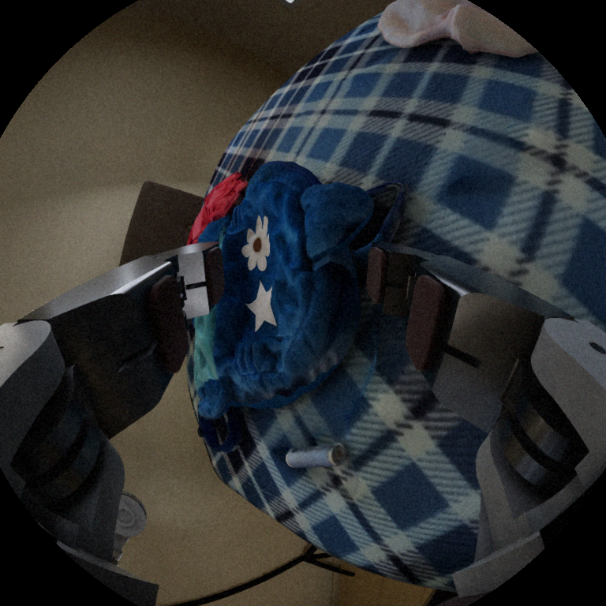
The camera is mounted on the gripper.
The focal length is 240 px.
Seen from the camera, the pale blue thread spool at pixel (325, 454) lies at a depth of 6.6 in.
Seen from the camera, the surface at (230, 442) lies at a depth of 11.3 in.
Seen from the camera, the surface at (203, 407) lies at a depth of 10.4 in.
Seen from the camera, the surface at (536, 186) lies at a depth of 3.5 in.
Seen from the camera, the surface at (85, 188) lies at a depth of 20.6 in.
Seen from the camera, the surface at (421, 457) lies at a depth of 5.1 in.
